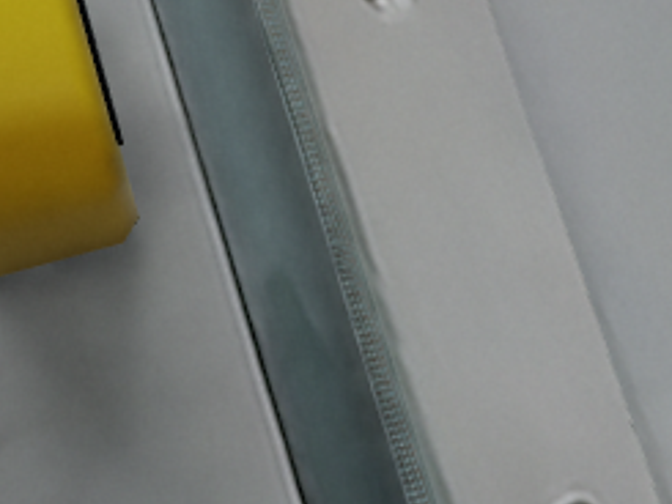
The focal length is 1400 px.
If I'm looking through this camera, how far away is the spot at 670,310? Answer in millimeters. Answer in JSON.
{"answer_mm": 284}

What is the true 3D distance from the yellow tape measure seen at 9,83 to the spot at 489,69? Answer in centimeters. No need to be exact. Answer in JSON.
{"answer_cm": 9}

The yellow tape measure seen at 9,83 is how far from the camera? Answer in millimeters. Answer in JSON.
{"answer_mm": 212}

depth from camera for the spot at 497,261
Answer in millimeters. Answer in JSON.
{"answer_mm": 247}

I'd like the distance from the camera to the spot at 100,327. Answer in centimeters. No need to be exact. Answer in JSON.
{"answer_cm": 26}

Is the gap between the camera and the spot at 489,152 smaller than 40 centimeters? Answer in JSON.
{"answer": true}

